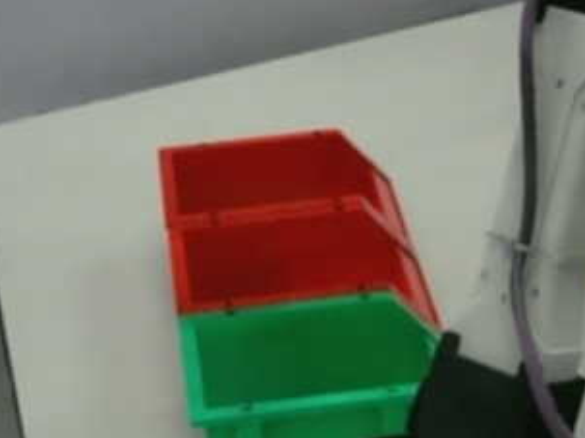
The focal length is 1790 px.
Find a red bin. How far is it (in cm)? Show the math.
Location: (342, 263)
Edges: (170, 251), (422, 271)
Span in the image = √((422 - 170)² + (271 - 251)²) = 253 px
Physical span ≈ 18.2 cm
Depth = focal length · physical span / span in the image = 1790 · 18.2 / 253 = 128.8 cm
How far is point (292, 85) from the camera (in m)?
1.638
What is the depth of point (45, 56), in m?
1.656
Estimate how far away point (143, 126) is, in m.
1.582
